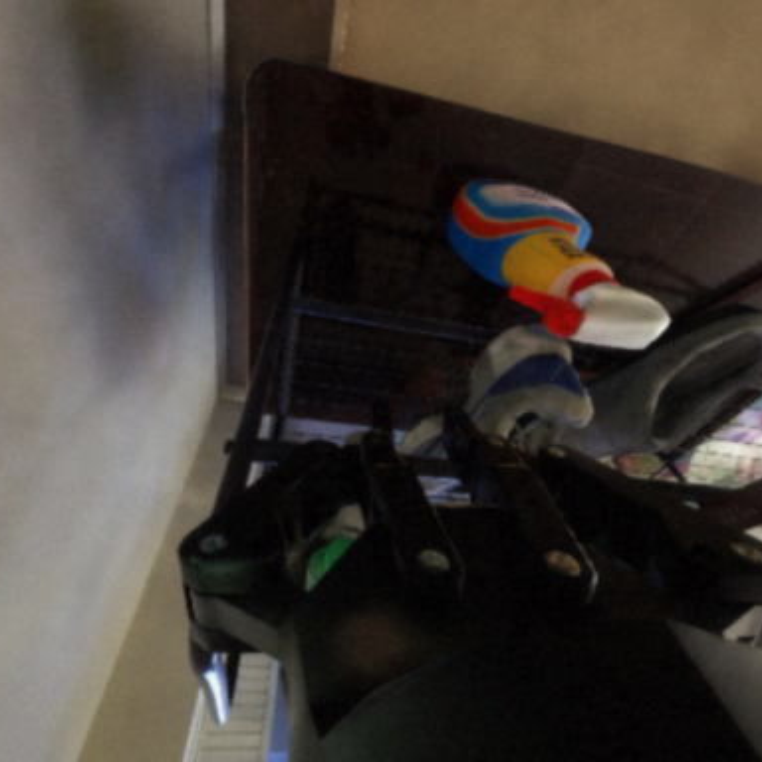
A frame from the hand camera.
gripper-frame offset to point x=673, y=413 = 12 in to the right / 3 in down / 8 in forward.
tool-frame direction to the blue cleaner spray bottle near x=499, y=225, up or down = Up.
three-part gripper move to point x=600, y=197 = 10 in to the right / 6 in up / 12 in forward.
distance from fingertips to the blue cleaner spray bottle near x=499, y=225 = 9 in.
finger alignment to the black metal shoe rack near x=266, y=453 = 3 in to the left / 1 in down.
